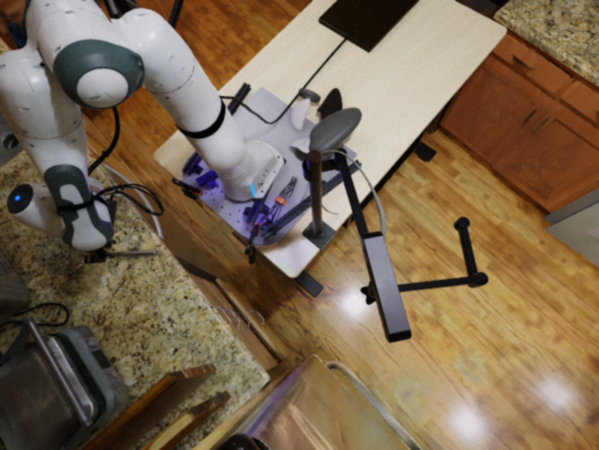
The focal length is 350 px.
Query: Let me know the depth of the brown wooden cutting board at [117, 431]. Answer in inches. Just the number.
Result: 27.8
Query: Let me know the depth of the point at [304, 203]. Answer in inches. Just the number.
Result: 44.3
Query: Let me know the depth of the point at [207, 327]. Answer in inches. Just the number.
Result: 42.2
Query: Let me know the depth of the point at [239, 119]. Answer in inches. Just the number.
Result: 49.6
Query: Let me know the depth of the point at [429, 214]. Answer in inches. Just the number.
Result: 80.5
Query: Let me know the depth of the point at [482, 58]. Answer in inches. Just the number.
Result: 50.0
